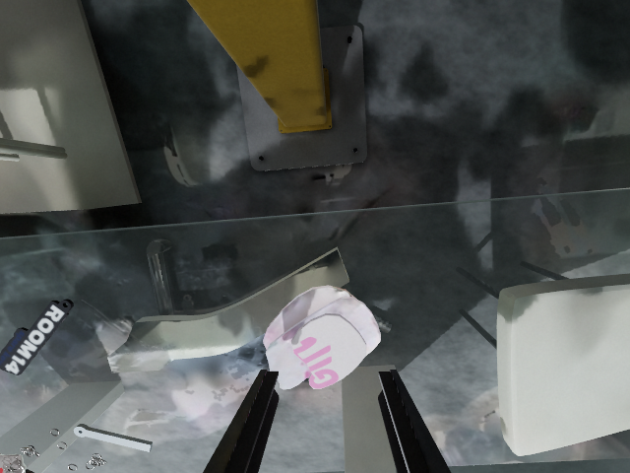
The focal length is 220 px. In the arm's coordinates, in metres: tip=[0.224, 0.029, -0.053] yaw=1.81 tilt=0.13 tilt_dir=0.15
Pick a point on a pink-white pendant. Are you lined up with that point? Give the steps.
Pink-white pendant: pixel (360, 317)
Going straight down, the gripper lands at: (329, 362)
Offset right in the image ≈ 0.023 m
Offset up in the image ≈ 0.036 m
Image right, in the arm's axes = (cos(yaw), sin(yaw)) = (cos(1.81), sin(1.81)) = (-0.237, 0.972)
Image up, in the arm's axes = (-sin(yaw), cos(yaw)) = (-0.972, -0.237)
Move = offset right * image right + offset up * image up = 0.023 * (-0.237, 0.972) + 0.036 * (-0.972, -0.237) = (-0.040, 0.014) m
Target = tip + move = (0.224, 0.029) + (-0.040, 0.014) = (0.184, 0.043) m
Length of the move = sqrt((-0.040)^2 + 0.014^2) = 0.042 m
Lined up (within 0.02 m)? 0.042 >= 0.02, so no
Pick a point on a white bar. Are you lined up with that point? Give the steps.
White bar: pixel (142, 443)
Going straight down, the gripper lands at: (329, 362)
Offset right in the image ≈ -0.164 m
Offset up in the image ≈ -0.090 m
Image right, in the arm's axes = (cos(yaw), sin(yaw)) = (cos(1.81), sin(1.81)) = (-0.237, 0.972)
Image up, in the arm's axes = (-sin(yaw), cos(yaw)) = (-0.972, -0.237)
Move = offset right * image right + offset up * image up = -0.164 * (-0.237, 0.972) + (-0.090) * (-0.972, -0.237) = (0.126, -0.138) m
Target = tip + move = (0.224, 0.029) + (0.126, -0.138) = (0.350, -0.109) m
Length of the move = sqrt(0.126^2 + (-0.138)^2) = 0.187 m
Lined up (within 0.02 m)? 0.187 >= 0.02, so no
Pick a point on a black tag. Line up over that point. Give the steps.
Black tag: pixel (17, 363)
Going straight down, the gripper lands at: (329, 362)
Offset right in the image ≈ -0.250 m
Offset up in the image ≈ -0.008 m
Image right, in the arm's axes = (cos(yaw), sin(yaw)) = (cos(1.81), sin(1.81)) = (-0.237, 0.972)
Image up, in the arm's axes = (-sin(yaw), cos(yaw)) = (-0.972, -0.237)
Move = offset right * image right + offset up * image up = -0.250 * (-0.237, 0.972) + (-0.008) * (-0.972, -0.237) = (0.067, -0.241) m
Target = tip + move = (0.224, 0.029) + (0.067, -0.241) = (0.291, -0.212) m
Length of the move = sqrt(0.067^2 + (-0.241)^2) = 0.250 m
Lined up already (within 0.02 m)? 0.250 >= 0.02, so no
